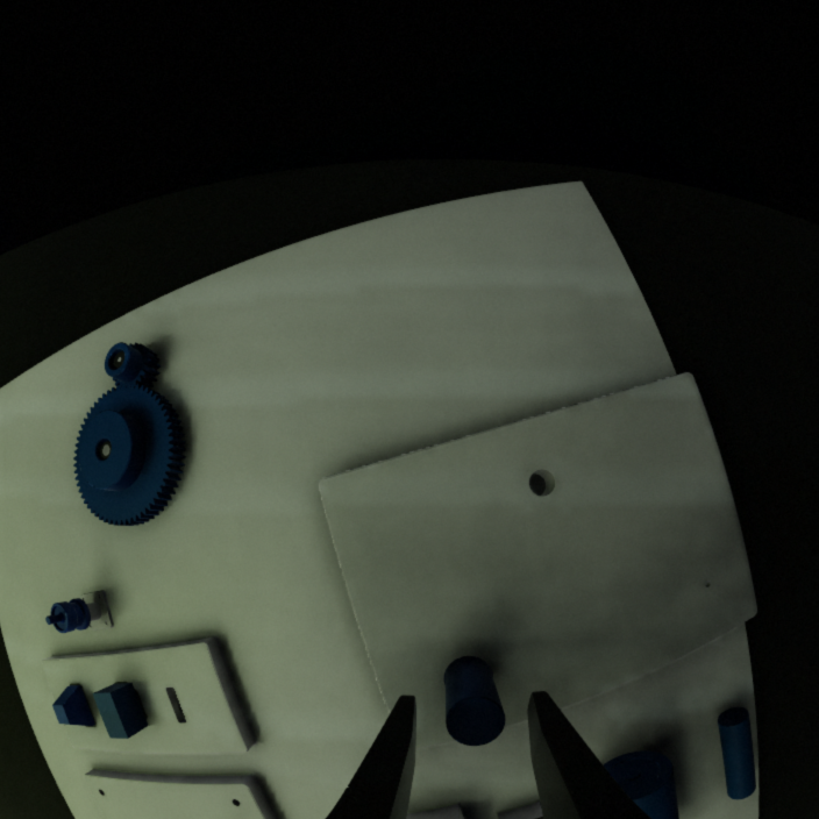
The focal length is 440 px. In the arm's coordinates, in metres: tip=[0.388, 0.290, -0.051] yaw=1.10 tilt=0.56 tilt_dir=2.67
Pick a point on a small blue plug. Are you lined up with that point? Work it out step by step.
Small blue plug: at (77, 617)
Where the gripper would land: (465, 658)
Offset right in the image ≈ -0.164 m
Offset up in the image ≈ 0.004 m
Image right, in the arm's axes = (cos(yaw), sin(yaw)) = (cos(1.10), sin(1.10)) = (0.454, 0.891)
Image up, in the arm's axes = (-sin(yaw), cos(yaw)) = (-0.891, 0.454)
Move = offset right × image right + offset up × image up = -0.164 × (0.454, 0.891) + 0.004 × (-0.891, 0.454) = (-0.078, -0.144) m
Target = tip + move = (0.388, 0.290) + (-0.078, -0.144) = (0.310, 0.146) m
Length of the move = √((-0.078)² + (-0.144)²) = 0.164 m
Lined up (within 0.02 m)? 0.164 ≥ 0.02, so no
